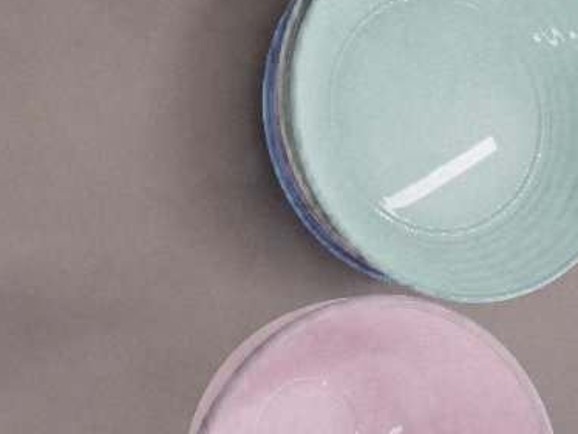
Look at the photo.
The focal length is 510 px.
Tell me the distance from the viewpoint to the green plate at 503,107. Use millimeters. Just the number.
323
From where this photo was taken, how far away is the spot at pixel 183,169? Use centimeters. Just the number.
27.9
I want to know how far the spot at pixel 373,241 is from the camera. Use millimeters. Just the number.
277
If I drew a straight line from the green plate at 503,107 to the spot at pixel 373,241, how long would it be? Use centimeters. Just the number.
11.8
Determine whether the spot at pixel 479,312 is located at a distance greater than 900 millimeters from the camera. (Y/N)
N
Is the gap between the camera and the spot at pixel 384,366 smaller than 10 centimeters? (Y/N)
N
